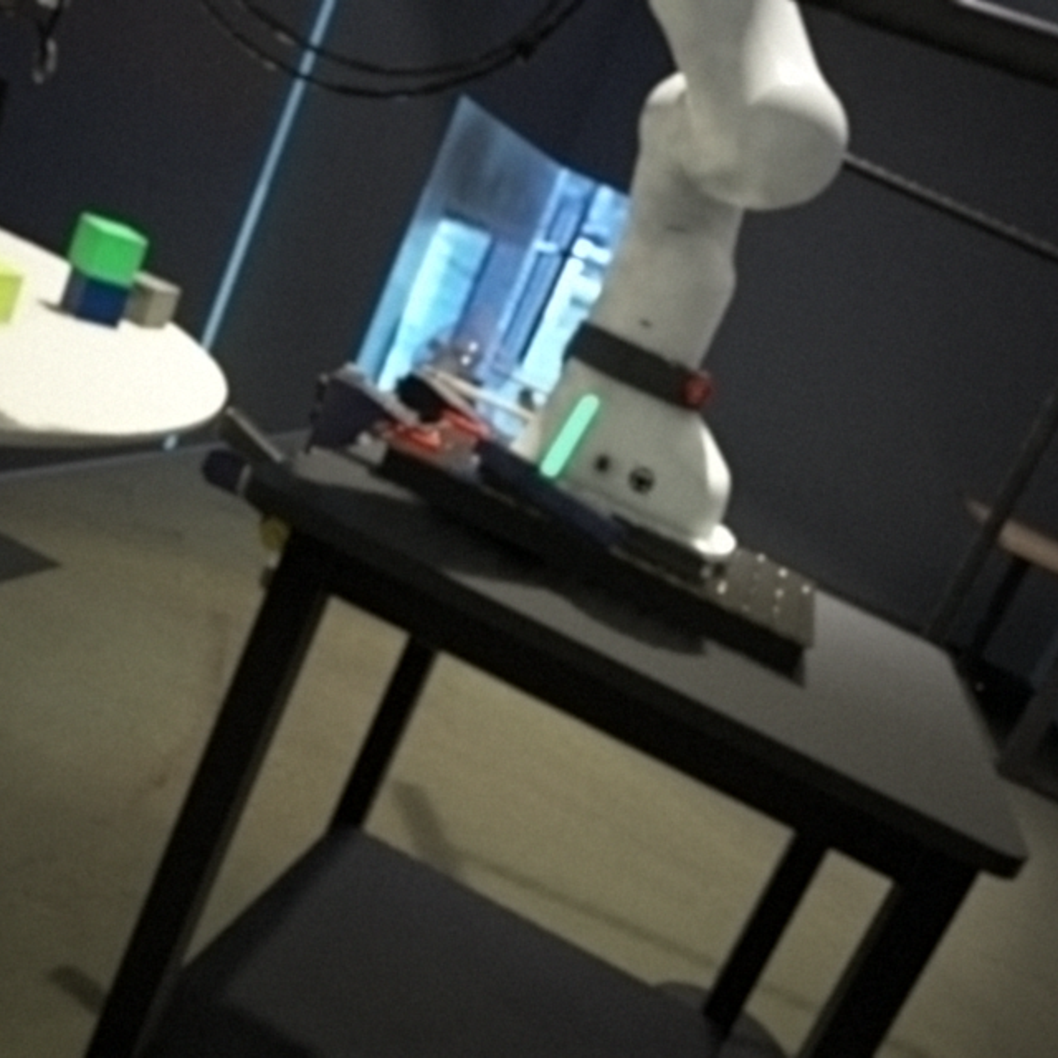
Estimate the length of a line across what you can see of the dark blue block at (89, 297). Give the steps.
Actual span ≈ 7.0 cm
Endpoints: (63, 288), (125, 310)
Span in the image = sqrt((125 - 63)^2 + (310 - 288)^2) = 66 px
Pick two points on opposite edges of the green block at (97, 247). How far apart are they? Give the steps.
Actual span ≈ 7.2 cm
Endpoints: (74, 240), (138, 262)
Span in the image = sqrt((138 - 74)^2 + (262 - 240)^2) = 68 px
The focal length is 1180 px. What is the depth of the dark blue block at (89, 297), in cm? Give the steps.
Depth = focal length * actual span / span in the image = 1180 * 7.0 / 66 = 125.2 cm
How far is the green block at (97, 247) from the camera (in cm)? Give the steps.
Depth = focal length * actual span / span in the image = 1180 * 7.2 / 68 = 124.9 cm
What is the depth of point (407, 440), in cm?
102.9
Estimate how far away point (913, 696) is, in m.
1.08
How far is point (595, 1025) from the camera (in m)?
1.30
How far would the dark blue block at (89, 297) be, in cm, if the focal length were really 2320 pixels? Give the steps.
Depth = focal length * actual span / span in the image = 2320 * 7.0 / 66 = 246.1 cm
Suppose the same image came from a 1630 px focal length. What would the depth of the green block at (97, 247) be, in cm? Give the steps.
Depth = focal length * actual span / span in the image = 1630 * 7.2 / 68 = 172.6 cm
